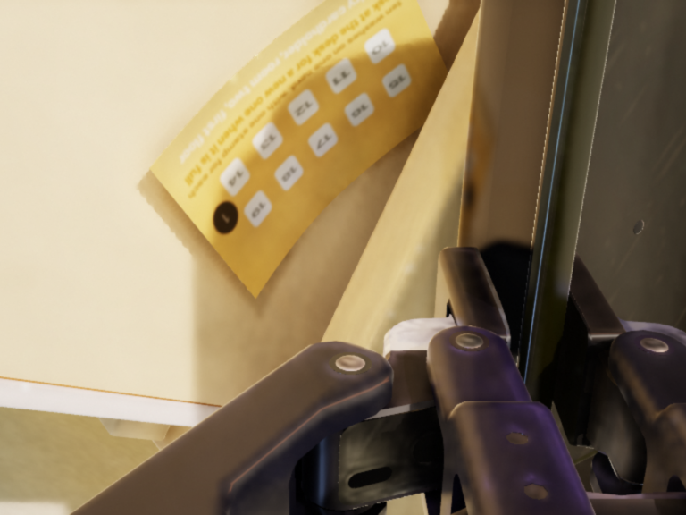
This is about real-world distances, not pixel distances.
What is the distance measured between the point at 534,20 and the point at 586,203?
0.064m

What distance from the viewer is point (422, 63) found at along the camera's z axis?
24.6 centimetres

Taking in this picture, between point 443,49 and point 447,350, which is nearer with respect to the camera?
point 447,350

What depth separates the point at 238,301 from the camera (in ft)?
0.811

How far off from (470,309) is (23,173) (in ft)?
0.368

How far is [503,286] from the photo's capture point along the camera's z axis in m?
0.160

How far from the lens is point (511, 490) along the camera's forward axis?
0.284 ft

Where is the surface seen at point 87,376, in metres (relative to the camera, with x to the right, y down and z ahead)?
(-0.067, 0.031, 0.228)

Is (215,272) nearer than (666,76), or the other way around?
(666,76)

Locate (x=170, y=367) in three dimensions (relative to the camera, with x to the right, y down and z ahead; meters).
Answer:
(-0.048, 0.031, 0.242)

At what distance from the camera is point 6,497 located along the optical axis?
1.261 ft

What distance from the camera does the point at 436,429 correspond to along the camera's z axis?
12.1 centimetres

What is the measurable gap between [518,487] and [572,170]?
0.055 meters

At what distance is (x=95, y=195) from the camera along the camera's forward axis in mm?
209

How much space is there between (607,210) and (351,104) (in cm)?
7.9

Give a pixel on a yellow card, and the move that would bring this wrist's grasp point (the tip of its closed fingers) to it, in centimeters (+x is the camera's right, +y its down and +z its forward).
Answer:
(352, 78), offset (-2.9, -5.6, 6.7)

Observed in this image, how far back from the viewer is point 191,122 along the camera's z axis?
0.212 meters
